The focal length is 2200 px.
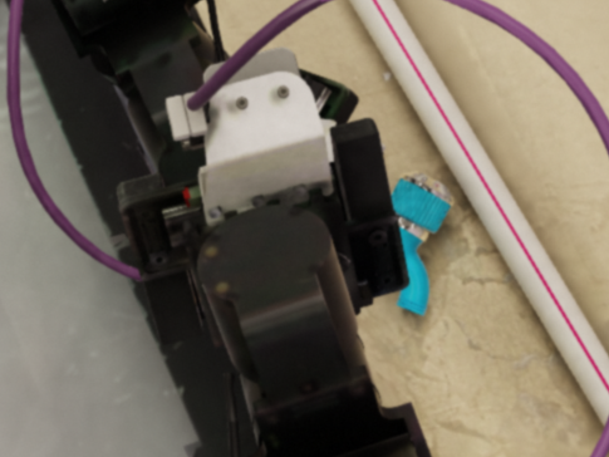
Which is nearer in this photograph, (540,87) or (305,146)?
(305,146)

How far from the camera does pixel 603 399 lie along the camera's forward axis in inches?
54.65

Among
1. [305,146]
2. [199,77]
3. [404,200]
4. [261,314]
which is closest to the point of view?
[261,314]

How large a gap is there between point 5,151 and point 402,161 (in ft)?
0.871

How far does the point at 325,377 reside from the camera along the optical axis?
0.902 metres

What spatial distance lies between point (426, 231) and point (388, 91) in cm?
10.8

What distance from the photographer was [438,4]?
1486mm

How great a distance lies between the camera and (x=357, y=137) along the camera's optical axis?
1015 mm

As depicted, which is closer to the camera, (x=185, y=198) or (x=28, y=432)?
(x=185, y=198)

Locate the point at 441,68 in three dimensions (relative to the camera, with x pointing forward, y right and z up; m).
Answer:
(1.475, 0.092, 0.107)

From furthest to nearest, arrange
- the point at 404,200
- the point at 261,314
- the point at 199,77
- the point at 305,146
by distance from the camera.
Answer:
the point at 404,200, the point at 199,77, the point at 305,146, the point at 261,314

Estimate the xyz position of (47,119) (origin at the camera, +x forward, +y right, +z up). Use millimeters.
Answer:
(1479, -173, 73)

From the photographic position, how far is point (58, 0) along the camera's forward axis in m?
1.182

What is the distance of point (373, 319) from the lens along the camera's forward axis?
1439 millimetres

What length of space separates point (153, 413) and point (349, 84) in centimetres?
25.6

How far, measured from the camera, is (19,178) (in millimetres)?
1471

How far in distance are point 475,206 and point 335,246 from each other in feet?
1.371

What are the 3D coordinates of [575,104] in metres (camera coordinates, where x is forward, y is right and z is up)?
(1.463, 0.180, 0.082)

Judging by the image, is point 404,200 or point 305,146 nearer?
point 305,146

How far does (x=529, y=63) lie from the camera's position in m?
1.472

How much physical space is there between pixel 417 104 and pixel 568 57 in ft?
0.358

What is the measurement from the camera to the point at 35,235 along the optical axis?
1461 millimetres

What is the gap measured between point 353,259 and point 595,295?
1.336 feet
